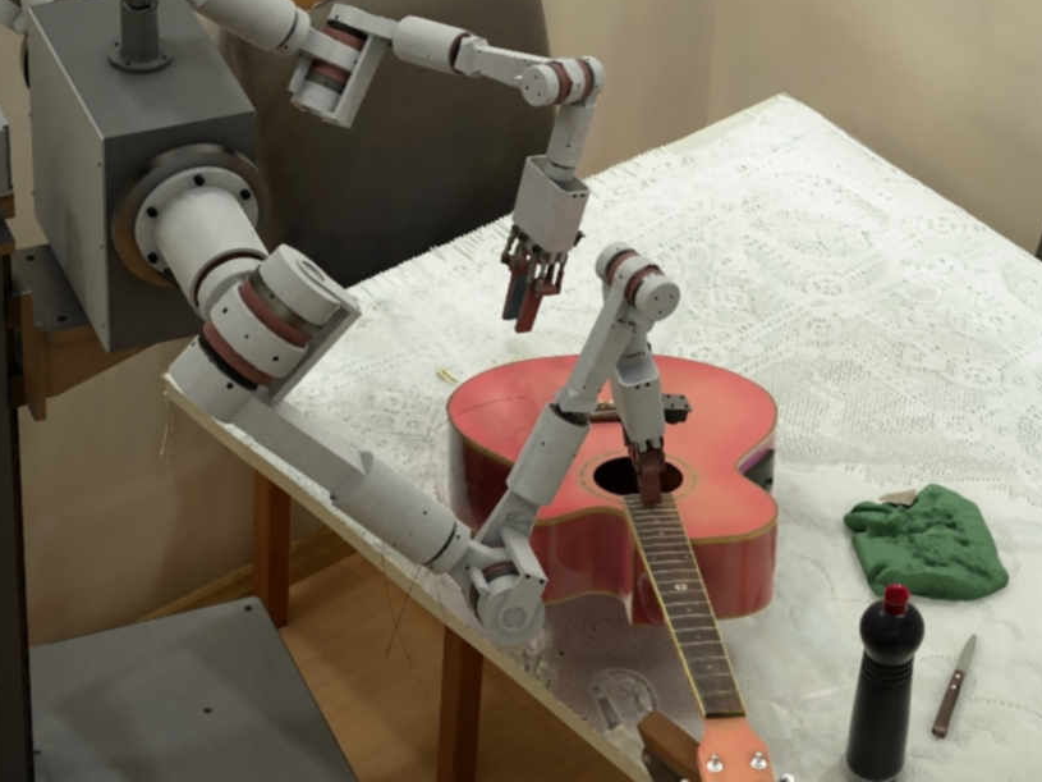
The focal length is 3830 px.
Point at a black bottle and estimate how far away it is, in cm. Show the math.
Position in the image: (875, 721)
Opposite edges: (856, 688), (911, 694)
Span in the image = √((911 - 856)² + (694 - 688)²) = 55 px
Physical span ≈ 5.8 cm
Depth = focal length · physical span / span in the image = 3830 · 5.8 / 55 = 403.9 cm
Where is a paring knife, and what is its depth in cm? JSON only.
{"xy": [954, 689], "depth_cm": 424.1}
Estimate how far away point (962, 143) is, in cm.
527.6
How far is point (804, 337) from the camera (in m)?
4.77
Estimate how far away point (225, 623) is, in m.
4.85
